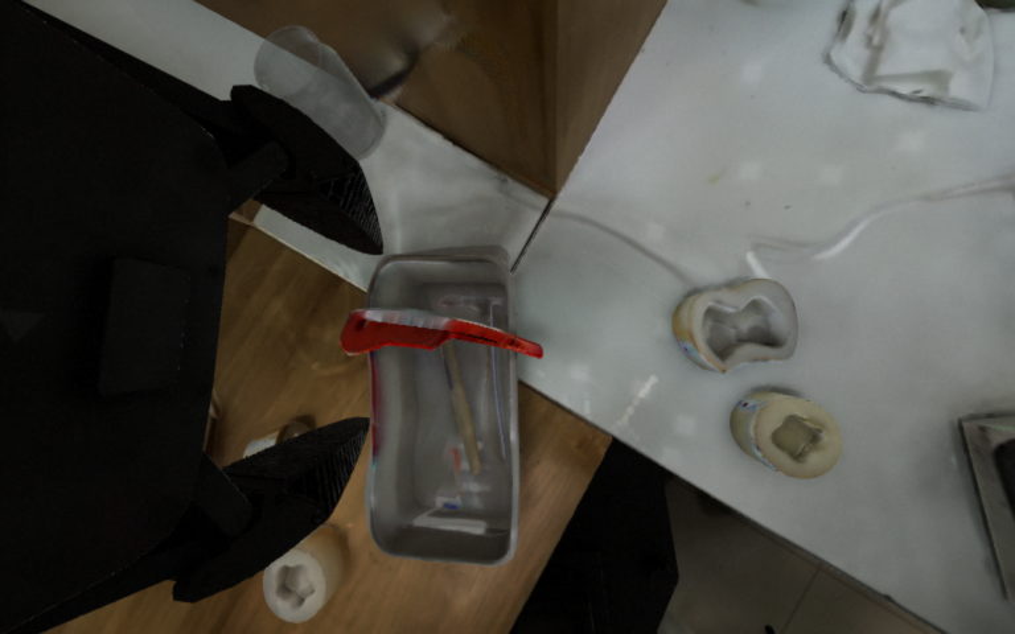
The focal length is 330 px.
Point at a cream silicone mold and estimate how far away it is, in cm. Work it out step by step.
Position in the image: (785, 444)
Edge pixels: (769, 467), (803, 399)
Apparent size = √((803 - 769)² + (467 - 399)²) = 76 px
Physical size ≈ 6.1 cm
Distance = focal length · physical size / apparent size = 330 · 6.1 / 76 = 26.5 cm
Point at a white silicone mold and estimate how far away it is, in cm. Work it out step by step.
Position in the image: (724, 313)
Edge pixels: (727, 286), (742, 365)
Apparent size = √((742 - 727)² + (365 - 286)²) = 80 px
Physical size ≈ 6.6 cm
Distance = focal length · physical size / apparent size = 330 · 6.6 / 80 = 27.2 cm
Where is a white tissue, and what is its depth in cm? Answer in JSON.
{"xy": [919, 35], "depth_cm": 28.6}
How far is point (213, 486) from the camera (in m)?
0.08
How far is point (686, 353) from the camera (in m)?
0.30
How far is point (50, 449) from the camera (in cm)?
4.5
